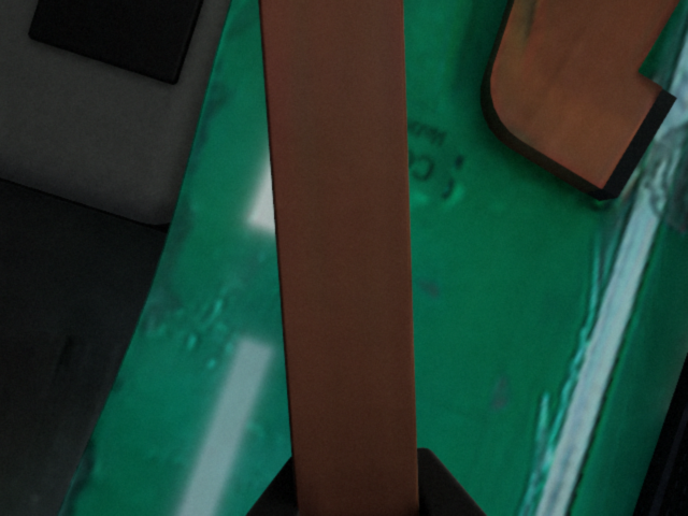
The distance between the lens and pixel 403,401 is 8 centimeters.
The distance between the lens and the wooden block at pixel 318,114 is 8 centimeters.
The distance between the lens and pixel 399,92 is 8 centimeters.
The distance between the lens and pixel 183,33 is 69 centimeters.
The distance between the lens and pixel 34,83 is 69 centimeters.
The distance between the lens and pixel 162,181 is 70 centimeters.
